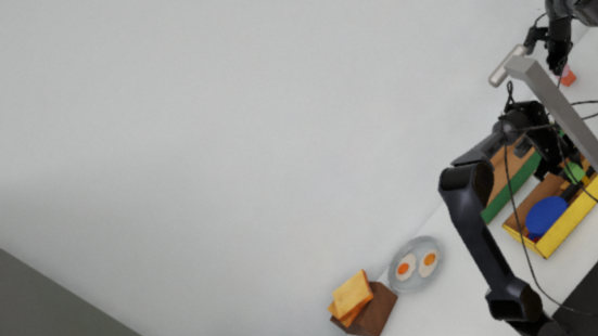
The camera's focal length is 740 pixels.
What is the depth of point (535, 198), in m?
1.847
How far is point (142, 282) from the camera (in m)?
1.866
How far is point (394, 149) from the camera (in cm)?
203.9
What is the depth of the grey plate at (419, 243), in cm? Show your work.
Actual span: about 18.1 cm
Edge pixels: (391, 287), (438, 241)
Span in the image = sqrt((438 - 391)^2 + (287 - 241)^2) = 66 px
Distance = focal length * actual span / span in the image = 740 * 18.1 / 66 = 202.9 cm
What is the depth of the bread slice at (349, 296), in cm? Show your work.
Actual span: about 11.7 cm
Edge pixels: (335, 308), (368, 282)
Span in the image = sqrt((368 - 335)^2 + (308 - 282)^2) = 42 px
Distance = focal length * actual span / span in the image = 740 * 11.7 / 42 = 206.1 cm
